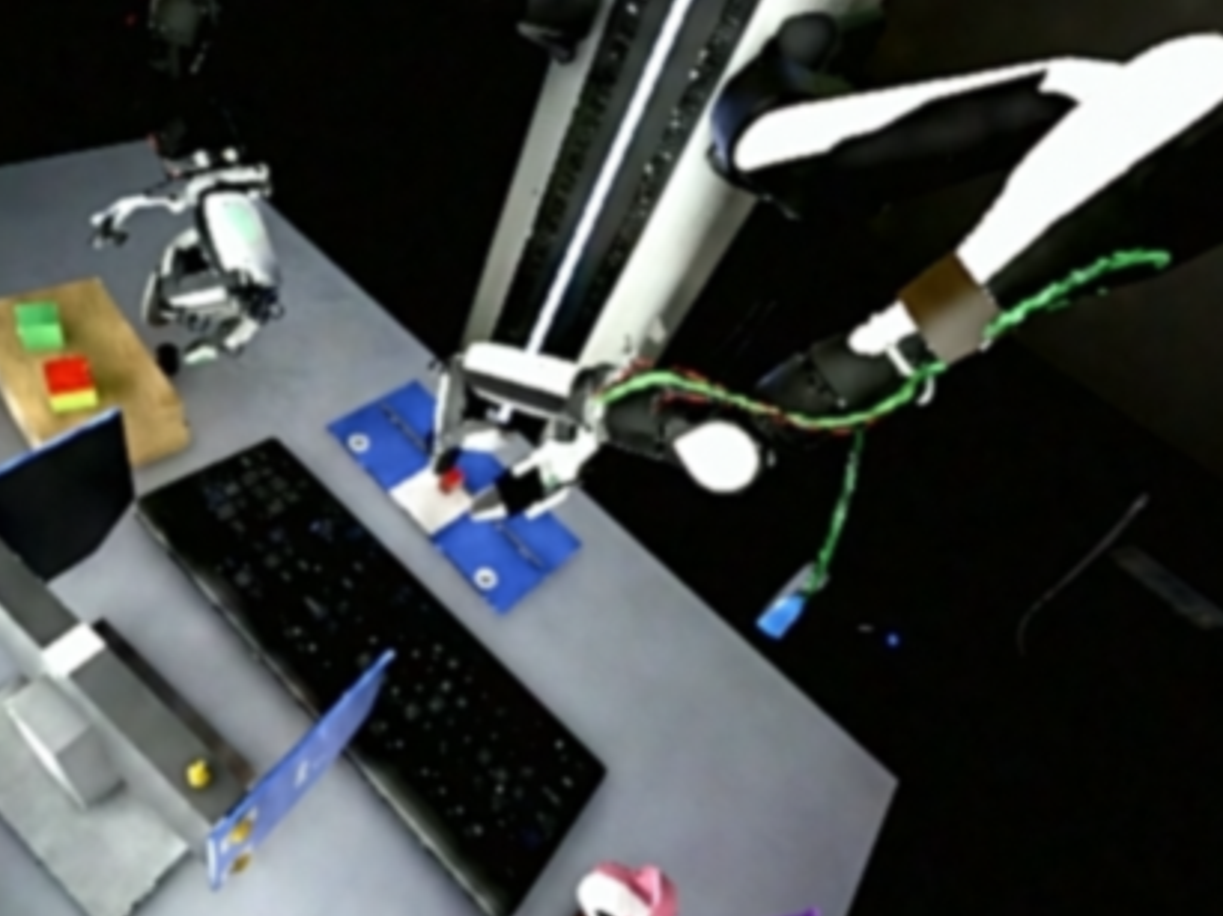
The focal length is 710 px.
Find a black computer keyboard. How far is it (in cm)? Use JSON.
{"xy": [281, 553], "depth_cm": 63.1}
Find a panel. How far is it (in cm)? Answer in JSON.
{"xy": [55, 502], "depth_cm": 49.7}
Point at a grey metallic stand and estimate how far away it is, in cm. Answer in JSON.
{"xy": [87, 807], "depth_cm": 48.6}
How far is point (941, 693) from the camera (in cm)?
172.9
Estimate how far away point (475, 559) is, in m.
0.716
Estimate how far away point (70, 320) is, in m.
0.675
